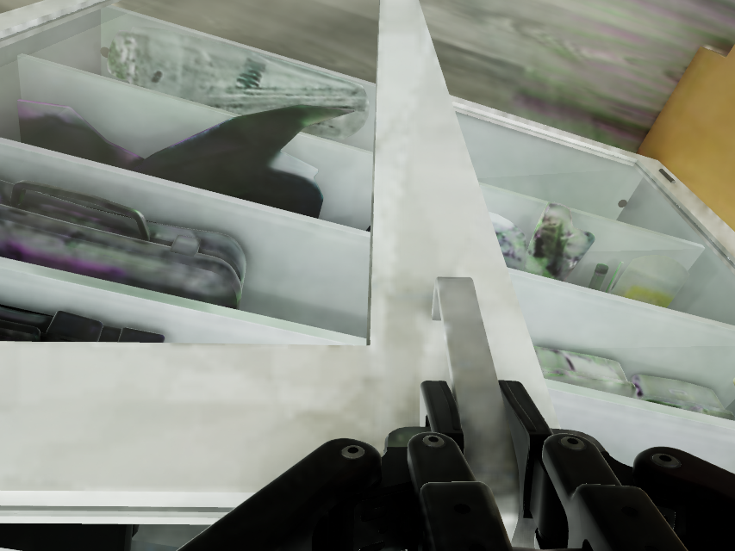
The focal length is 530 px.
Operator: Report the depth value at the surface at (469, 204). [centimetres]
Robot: 30 centimetres
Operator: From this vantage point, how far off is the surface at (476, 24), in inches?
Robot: 46 inches
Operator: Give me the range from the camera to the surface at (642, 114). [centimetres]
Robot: 127 centimetres
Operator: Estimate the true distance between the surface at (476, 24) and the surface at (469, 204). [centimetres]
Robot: 102 centimetres
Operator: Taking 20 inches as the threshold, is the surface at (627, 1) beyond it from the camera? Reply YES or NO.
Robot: YES
